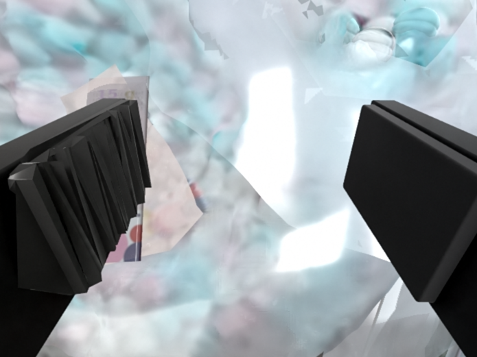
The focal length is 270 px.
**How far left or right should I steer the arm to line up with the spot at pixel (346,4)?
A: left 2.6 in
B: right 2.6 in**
B

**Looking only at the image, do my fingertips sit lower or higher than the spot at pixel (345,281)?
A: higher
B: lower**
A

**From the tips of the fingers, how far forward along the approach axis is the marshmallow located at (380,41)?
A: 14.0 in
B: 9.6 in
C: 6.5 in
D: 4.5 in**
D

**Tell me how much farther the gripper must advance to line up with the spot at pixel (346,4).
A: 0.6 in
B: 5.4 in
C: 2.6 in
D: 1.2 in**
B

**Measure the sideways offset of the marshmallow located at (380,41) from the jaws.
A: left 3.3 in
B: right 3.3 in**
B

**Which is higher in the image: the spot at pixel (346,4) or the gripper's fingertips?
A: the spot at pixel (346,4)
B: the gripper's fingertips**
A

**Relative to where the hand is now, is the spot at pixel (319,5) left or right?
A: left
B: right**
B

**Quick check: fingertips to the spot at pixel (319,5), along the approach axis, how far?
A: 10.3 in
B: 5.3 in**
B

